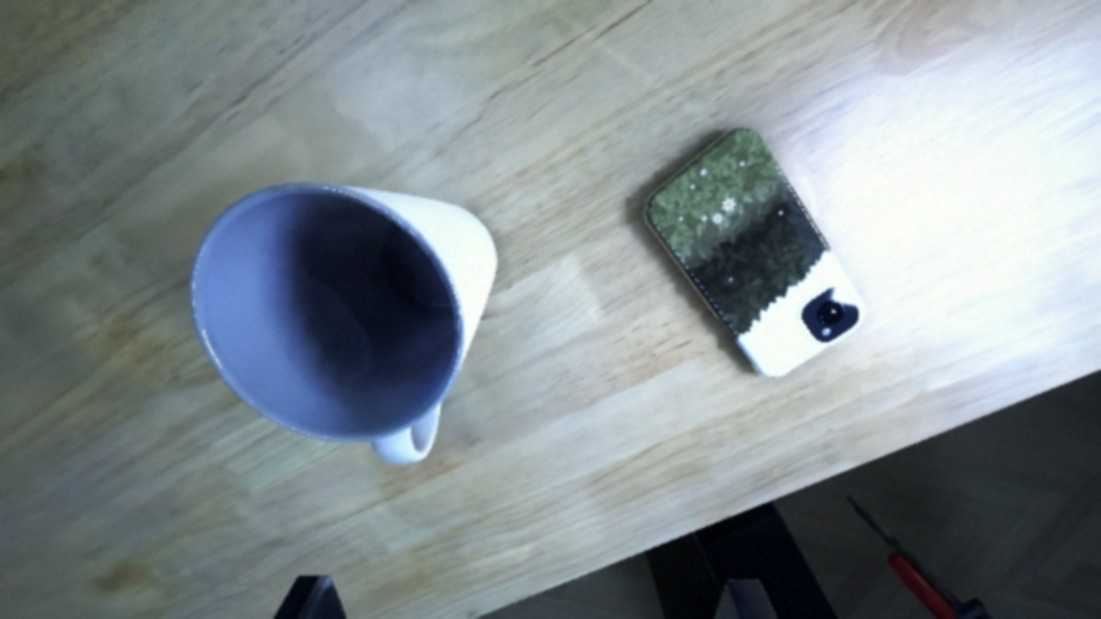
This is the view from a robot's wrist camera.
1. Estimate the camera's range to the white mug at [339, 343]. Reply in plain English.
It's 16.9 centimetres away.
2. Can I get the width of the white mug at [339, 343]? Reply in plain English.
About 8.4 centimetres.
